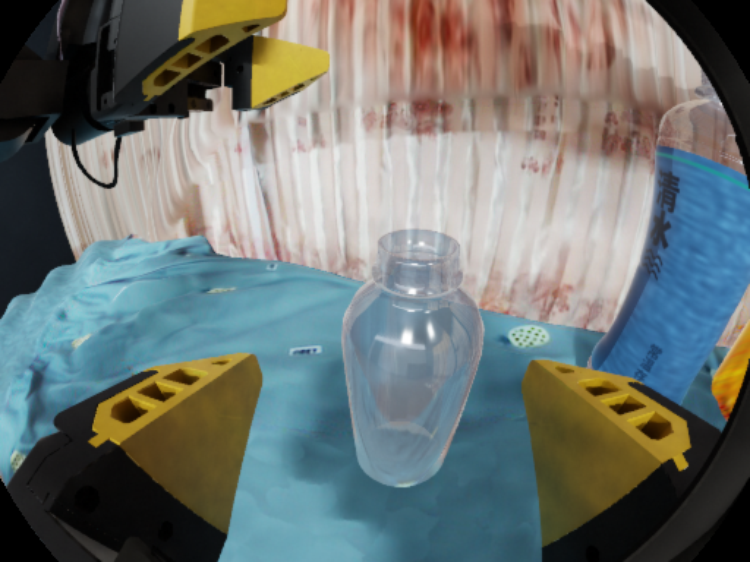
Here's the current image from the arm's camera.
> The surface at 683,296 within 69 millimetres of the fingers' ends?
no
> Are my fingertips within 70 millimetres of the surface at 700,278?
no
> What forward distance along the gripper's axis separates the fingertips from the surface at 667,331? Tell me briefly.
The surface at 667,331 is 18 millimetres ahead.
> If you want to line up with the surface at 667,331, is it a left or a right move? Tell me briefly.
Right for the surface at 667,331.
